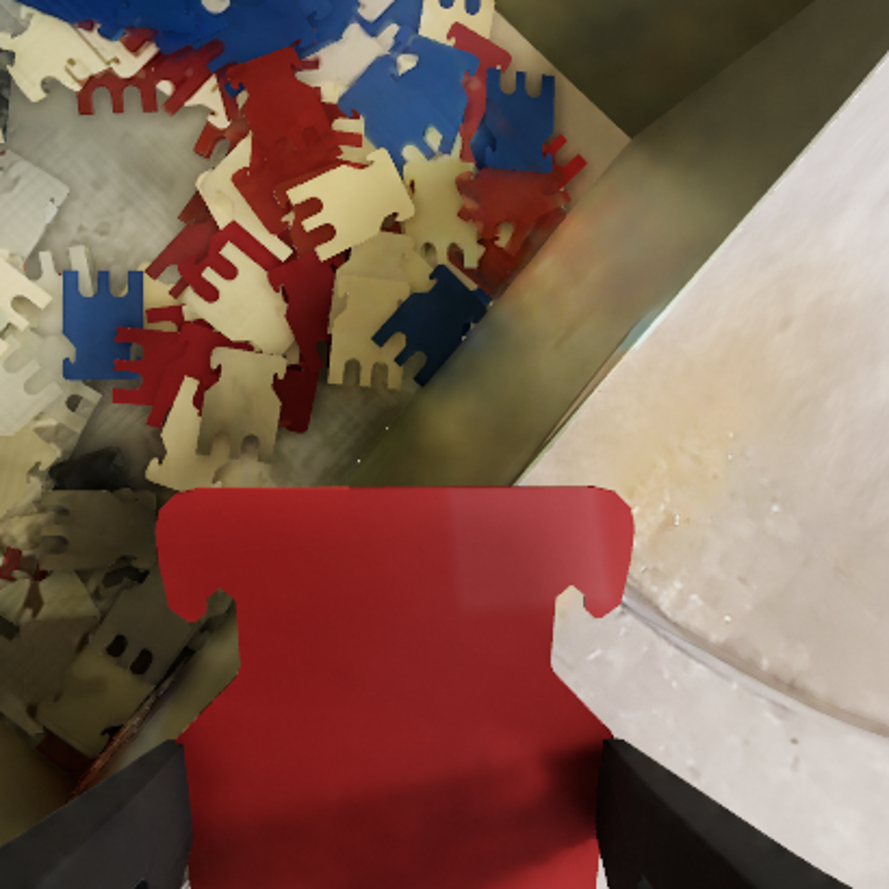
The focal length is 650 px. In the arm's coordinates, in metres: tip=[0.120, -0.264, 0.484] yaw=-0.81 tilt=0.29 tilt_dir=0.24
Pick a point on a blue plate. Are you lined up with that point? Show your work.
Blue plate: pixel (94, 358)
Going straight down, the gripper lands at: (316, 496)
Error right in the image ≈ -0.159 m
Error up in the image ≈ 0.099 m
Image right, in the arm's axes = (cos(yaw), sin(yaw)) = (cos(-0.81), sin(-0.81)) = (0.689, -0.724)
Image up, in the arm's axes = (-sin(yaw), cos(yaw)) = (0.724, 0.689)
Move = error right · image right + error up · image up = -0.159 · (0.689, -0.724) + 0.099 · (0.724, 0.689) = (-0.038, 0.183) m
New position = tip + move = (0.120, -0.264) + (-0.038, 0.183) = (0.082, -0.081) m
Distance to move = √((-0.038)² + 0.183²) = 0.187 m
Lined up (within 0.02 m)? 0.187 ≥ 0.02, so no
